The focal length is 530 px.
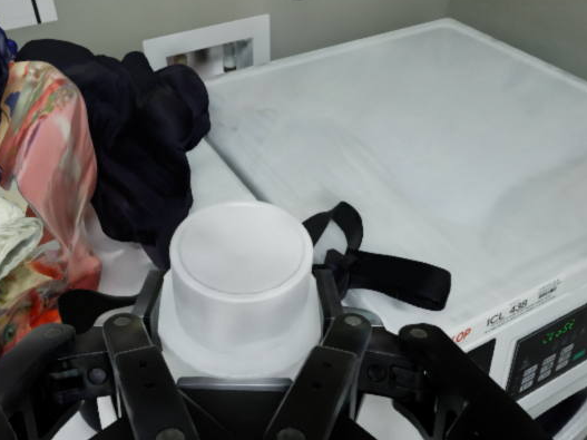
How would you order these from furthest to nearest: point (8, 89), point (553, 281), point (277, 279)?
point (553, 281), point (8, 89), point (277, 279)

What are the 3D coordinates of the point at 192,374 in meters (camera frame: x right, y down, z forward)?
(-0.033, 0.050, 0.171)

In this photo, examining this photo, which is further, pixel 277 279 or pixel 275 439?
pixel 277 279

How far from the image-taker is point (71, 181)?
0.533m

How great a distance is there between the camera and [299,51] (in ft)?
4.041

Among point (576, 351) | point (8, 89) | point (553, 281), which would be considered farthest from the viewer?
point (576, 351)

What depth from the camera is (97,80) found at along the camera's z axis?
2.071 feet

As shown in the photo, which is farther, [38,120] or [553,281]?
[553,281]

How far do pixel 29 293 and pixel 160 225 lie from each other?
16.4cm

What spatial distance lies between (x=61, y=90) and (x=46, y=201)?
0.120 metres

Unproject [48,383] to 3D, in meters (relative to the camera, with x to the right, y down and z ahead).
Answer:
(-0.073, 0.049, 0.153)

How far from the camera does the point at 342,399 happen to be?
126 millimetres

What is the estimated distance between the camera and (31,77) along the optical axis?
1.699 ft

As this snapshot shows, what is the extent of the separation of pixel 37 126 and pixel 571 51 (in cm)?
111.5

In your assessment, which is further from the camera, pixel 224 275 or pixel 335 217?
pixel 335 217

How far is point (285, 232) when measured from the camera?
17.5 cm

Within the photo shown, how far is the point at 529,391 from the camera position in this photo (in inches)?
30.02

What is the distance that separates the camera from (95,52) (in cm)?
96.3

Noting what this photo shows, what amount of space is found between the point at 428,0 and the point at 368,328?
1379 millimetres

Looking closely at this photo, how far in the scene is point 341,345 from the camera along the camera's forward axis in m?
0.149

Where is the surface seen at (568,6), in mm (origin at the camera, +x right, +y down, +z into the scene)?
(567, -443, 1143)

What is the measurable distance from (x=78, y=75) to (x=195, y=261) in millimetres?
538

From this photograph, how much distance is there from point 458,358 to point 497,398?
1.7 centimetres
